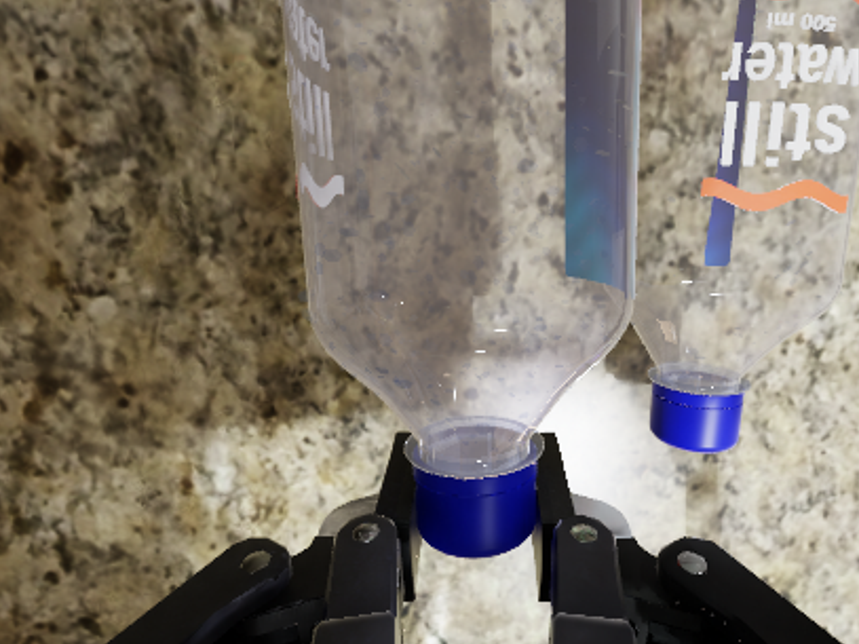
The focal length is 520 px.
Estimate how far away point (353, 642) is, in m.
0.073
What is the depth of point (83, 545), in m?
0.197
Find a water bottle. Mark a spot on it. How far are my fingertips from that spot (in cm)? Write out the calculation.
Where the fingertips would meet: pixel (477, 459), depth ~ 14.4 cm
Water bottle: pixel (437, 153), depth ~ 7.8 cm
Forward = object depth - fingertip depth = 7.8 - 14.4 = -6.6 cm
Right of the fingertips ~ -0.5 cm
Down from the fingertips ~ -6.4 cm
Straight-line distance = sqrt(forward**2 + right**2 + down**2) = sqrt((-6.6)**2 + (-0.5)**2 + (-6.4)**2) = 9.2 cm
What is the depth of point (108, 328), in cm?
18.2
